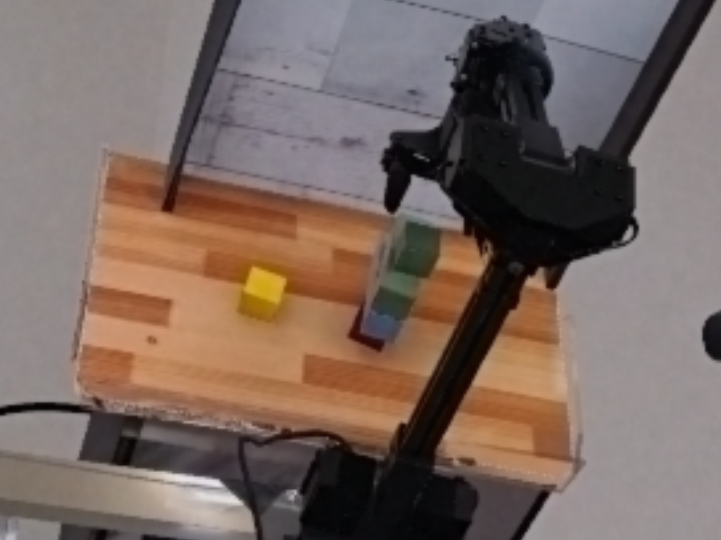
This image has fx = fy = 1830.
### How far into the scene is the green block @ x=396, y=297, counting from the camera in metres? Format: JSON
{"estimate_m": 1.40}

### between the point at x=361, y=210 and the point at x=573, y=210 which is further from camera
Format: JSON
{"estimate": "point at x=361, y=210"}

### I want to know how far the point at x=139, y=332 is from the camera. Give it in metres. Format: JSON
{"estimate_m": 1.42}

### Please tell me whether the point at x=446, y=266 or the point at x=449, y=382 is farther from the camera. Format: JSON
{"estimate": "point at x=446, y=266"}

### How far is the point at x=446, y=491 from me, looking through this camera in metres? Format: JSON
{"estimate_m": 1.17}

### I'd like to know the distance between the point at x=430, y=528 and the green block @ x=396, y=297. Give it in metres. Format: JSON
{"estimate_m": 0.28}

